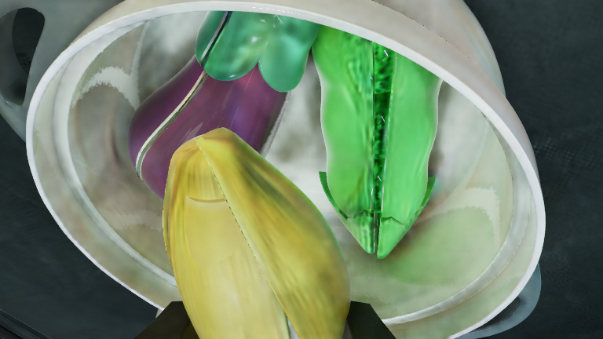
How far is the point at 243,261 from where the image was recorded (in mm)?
81

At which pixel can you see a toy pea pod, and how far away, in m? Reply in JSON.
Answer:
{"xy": [412, 92], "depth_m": 0.120}

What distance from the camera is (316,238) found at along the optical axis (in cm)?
8.9

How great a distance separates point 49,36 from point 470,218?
114 millimetres

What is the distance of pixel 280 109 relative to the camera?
13.6 cm

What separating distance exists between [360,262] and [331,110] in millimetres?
61

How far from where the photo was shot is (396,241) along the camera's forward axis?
0.16m

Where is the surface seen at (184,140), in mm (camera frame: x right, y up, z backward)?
(-31, 8, -134)

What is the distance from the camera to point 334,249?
0.307 ft

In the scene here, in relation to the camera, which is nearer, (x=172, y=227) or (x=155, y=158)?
(x=172, y=227)

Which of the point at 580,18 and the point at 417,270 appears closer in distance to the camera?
the point at 580,18

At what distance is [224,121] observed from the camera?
0.13 meters

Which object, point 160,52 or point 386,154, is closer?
point 386,154

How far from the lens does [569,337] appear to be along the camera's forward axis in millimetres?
228

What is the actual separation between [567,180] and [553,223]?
0.071 feet

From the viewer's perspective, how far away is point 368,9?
0.267 feet

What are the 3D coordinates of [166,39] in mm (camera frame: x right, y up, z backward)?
(-40, 38, -151)

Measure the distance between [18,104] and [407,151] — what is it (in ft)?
0.31
